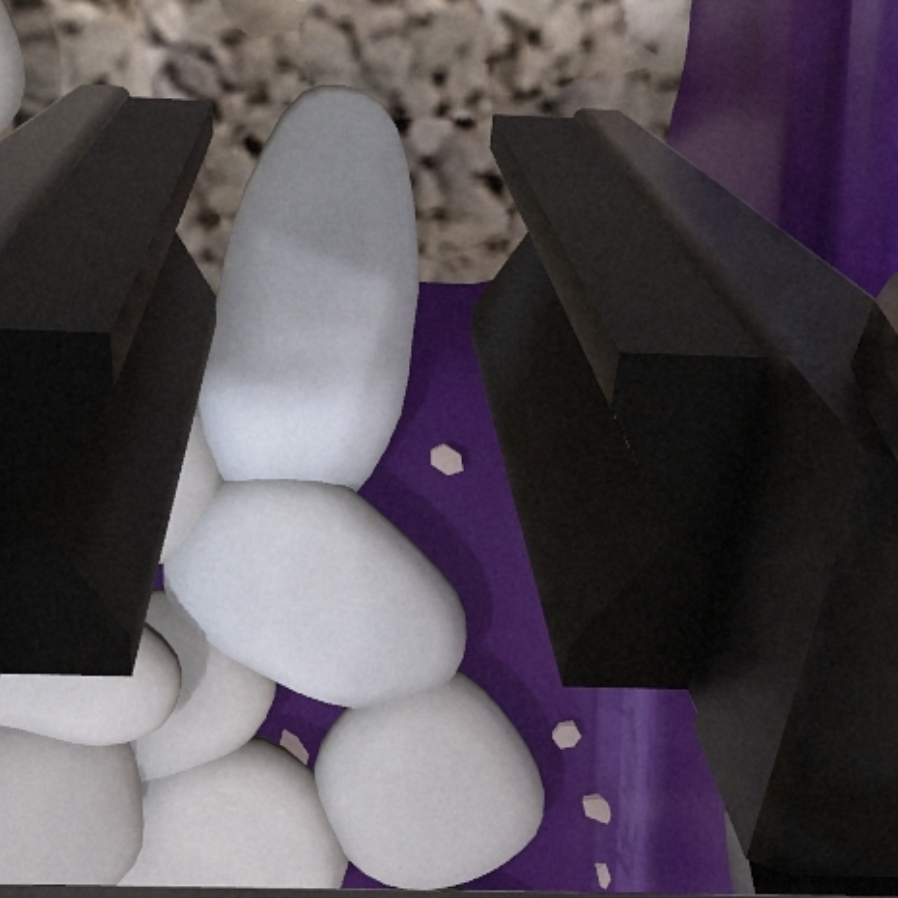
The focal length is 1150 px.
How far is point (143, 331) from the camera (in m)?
0.089
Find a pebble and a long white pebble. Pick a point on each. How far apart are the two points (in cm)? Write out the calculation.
Pebble: pixel (420, 781), depth ≈ 13.3 cm
Long white pebble: pixel (315, 190), depth ≈ 11.1 cm
Offset across the image ≈ 6.4 cm
Depth offset = 13.3 − 11.1 = 2.2 cm
Total distance = √(offset across the image² + depth offset²) = √(6.4² + 2.2²) = 6.8 cm
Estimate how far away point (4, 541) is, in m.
0.062
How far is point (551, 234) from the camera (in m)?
0.075
